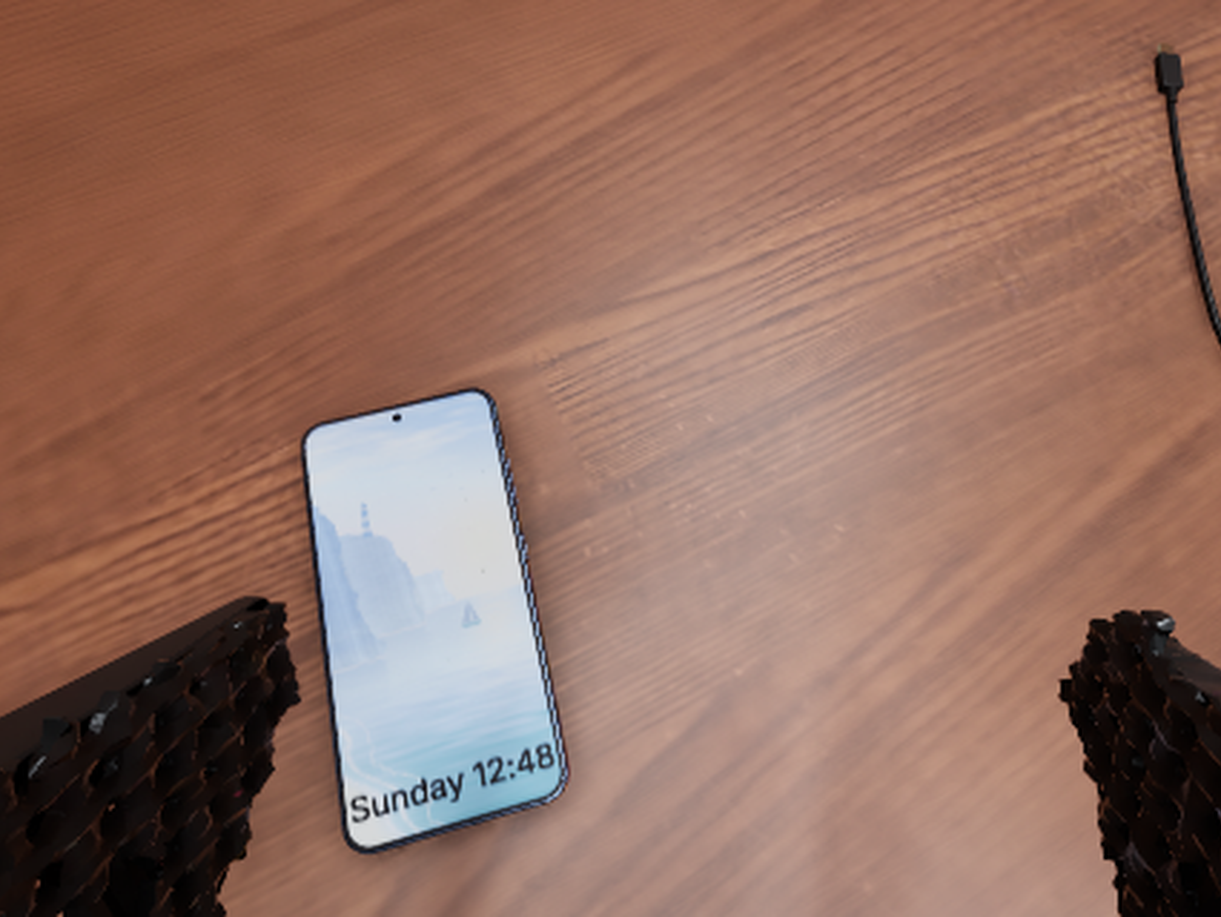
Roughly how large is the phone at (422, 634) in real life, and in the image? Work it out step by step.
Physical span ≈ 15.8 cm
Edges: (378, 407), (461, 827)
Span in pixels = √((461 − 378)² + (827 − 407)²) = 428 px
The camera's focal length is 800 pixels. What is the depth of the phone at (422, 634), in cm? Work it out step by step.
Distance = focal length × physical span ÷ span in pixels = 800 × 15.8 ÷ 428 = 29.5 cm
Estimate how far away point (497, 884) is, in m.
0.267
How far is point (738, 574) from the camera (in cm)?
30.7
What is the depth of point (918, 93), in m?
0.394
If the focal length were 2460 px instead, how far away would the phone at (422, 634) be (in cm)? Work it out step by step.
Distance = focal length × physical span ÷ span in pixels = 2460 × 15.8 ÷ 428 = 90.8 cm
